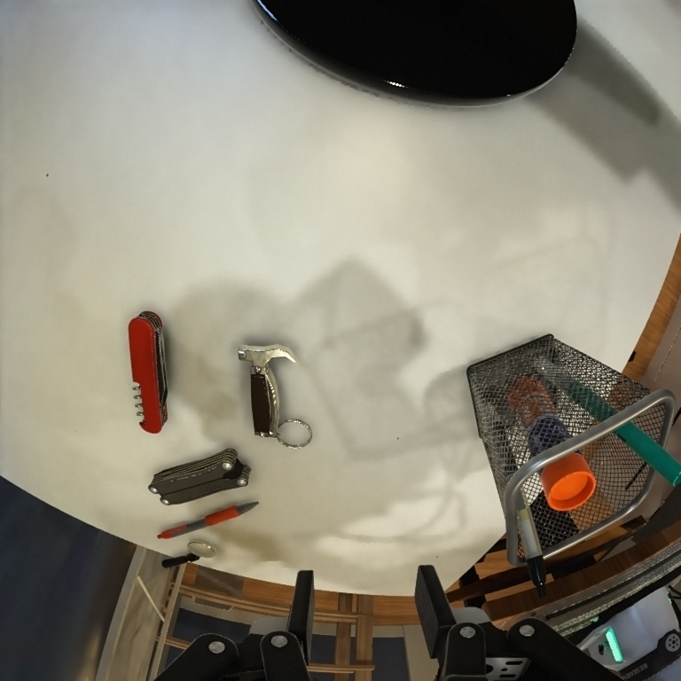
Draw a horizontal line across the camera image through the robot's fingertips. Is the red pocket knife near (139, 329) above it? Yes.
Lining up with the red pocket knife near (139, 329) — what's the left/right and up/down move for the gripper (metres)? Left 0.132m, up 0.109m.
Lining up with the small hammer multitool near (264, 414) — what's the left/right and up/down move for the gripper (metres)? Left 0.059m, up 0.054m.
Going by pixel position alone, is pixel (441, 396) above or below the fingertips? Above.
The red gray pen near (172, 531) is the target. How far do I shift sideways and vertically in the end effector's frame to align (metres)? Left 0.176m, down 0.088m.
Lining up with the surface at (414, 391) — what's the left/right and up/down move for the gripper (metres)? Right 0.039m, up 0.067m.
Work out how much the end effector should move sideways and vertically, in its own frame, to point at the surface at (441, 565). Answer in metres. Right 0.104m, down 0.157m.
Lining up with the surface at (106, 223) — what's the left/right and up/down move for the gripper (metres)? Left 0.156m, up 0.175m.
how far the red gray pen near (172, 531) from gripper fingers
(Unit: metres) Around 0.250m.
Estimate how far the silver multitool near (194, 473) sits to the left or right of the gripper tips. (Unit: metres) Left 0.121m.
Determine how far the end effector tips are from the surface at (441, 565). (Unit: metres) Around 0.276m.
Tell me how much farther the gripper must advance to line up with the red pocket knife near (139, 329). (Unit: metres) Around 0.067m.
